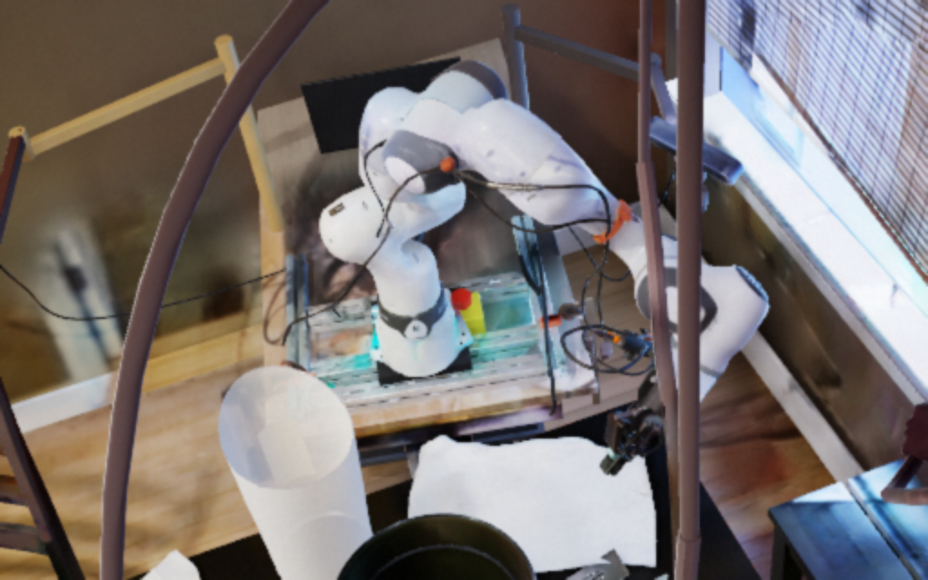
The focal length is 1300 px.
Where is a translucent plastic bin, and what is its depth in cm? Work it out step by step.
Position in the image: (283, 443)
Edges: (243, 497), (356, 446)
Size in pixels = √((356 - 243)² + (497 - 446)²) = 124 px
Actual size ≈ 18.9 cm
Depth = focal length × actual size / size in pixels = 1300 × 18.9 / 124 = 198.1 cm
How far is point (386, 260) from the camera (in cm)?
212.8
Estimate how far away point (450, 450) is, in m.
2.186
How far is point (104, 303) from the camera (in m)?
3.288
